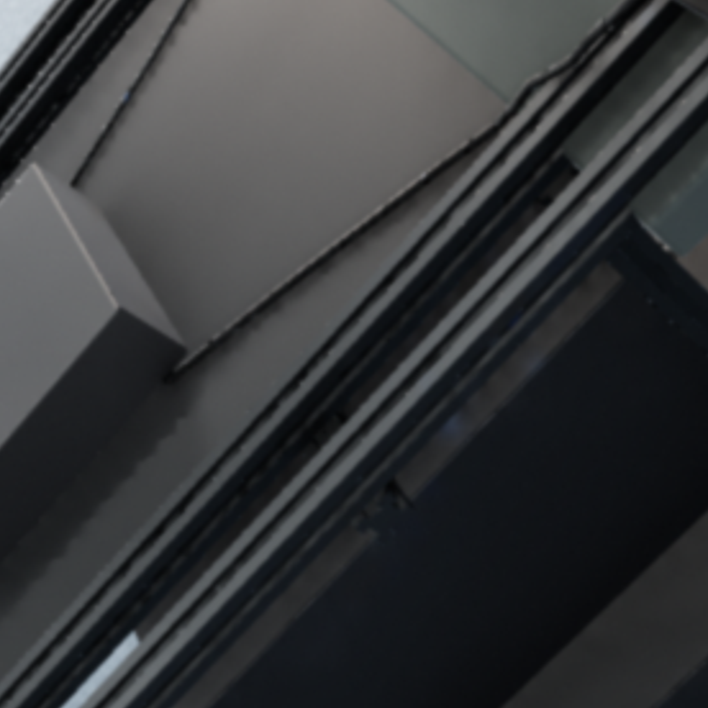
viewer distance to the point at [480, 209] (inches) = 34
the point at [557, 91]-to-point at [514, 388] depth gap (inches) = 9
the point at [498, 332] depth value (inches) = 32
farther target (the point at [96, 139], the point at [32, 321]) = point at [96, 139]
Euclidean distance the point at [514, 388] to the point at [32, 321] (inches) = 14
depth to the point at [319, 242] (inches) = 38
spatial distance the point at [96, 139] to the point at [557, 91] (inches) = 19
